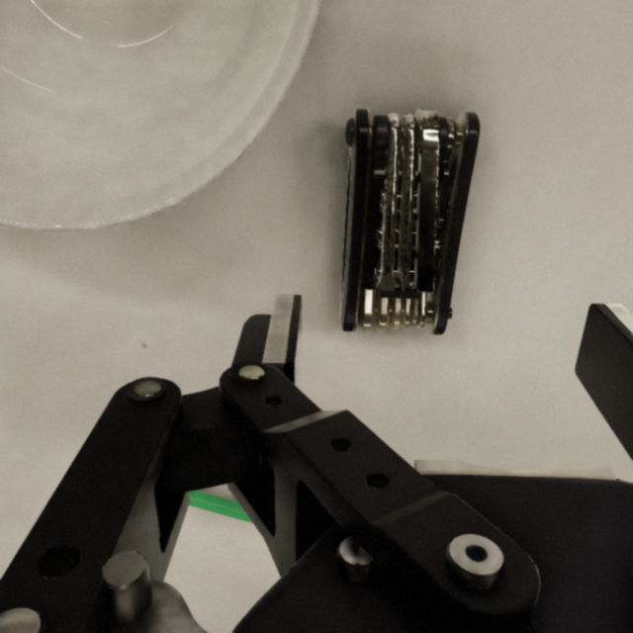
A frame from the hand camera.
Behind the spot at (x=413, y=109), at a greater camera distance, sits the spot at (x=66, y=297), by 3.7 cm.
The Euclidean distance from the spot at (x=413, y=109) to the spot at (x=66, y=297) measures 16.7 cm.
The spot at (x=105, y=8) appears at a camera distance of 21.1 cm.
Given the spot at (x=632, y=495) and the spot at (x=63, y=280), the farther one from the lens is the spot at (x=63, y=280).
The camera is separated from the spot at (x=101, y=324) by 27.2 cm.
